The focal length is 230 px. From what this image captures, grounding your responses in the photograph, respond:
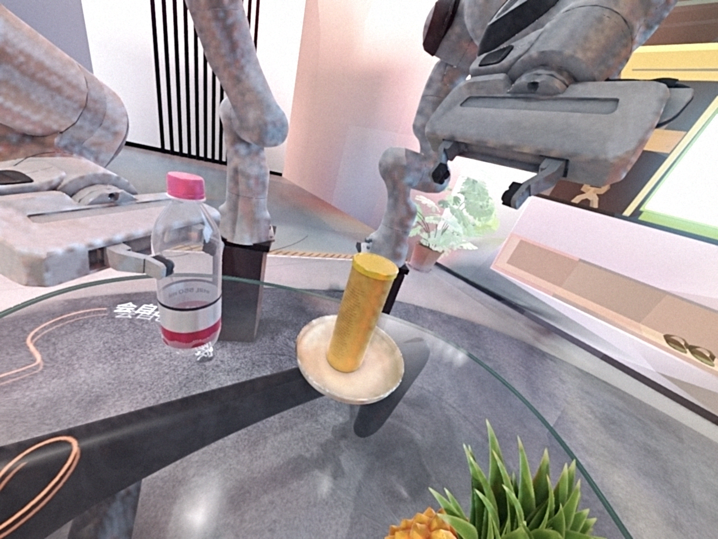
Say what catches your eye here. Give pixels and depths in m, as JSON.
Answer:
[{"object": "potted plant", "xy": [440, 242], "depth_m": 1.966}, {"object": "yellow chips can", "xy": [355, 339], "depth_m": 0.372}, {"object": "pineapple", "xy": [527, 511], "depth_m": 0.125}, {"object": "water bottle", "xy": [185, 332], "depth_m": 0.277}, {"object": "beige plate", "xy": [373, 386], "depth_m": 0.398}]

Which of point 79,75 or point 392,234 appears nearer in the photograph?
point 79,75

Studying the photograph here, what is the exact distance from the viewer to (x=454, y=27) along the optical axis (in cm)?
53.0

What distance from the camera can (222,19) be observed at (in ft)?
1.530

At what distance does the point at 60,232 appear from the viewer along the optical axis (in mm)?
196

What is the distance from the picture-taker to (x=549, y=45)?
20.9 cm

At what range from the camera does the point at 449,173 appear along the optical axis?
278 mm

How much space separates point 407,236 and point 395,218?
0.278 feet

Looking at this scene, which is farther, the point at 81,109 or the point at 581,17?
the point at 81,109

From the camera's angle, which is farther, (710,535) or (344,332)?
(710,535)

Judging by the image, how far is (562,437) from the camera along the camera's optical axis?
2.954 feet

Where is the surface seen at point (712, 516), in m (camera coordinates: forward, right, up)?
(0.785, 1.185, -0.827)

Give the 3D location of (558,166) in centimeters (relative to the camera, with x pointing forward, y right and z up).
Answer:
(19.9, 17.0, 8.7)

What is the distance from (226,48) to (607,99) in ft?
2.143

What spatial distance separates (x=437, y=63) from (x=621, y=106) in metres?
0.645

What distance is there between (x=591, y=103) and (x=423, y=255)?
6.145 feet

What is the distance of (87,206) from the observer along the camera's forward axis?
0.772 ft

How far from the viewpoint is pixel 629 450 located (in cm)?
93.9
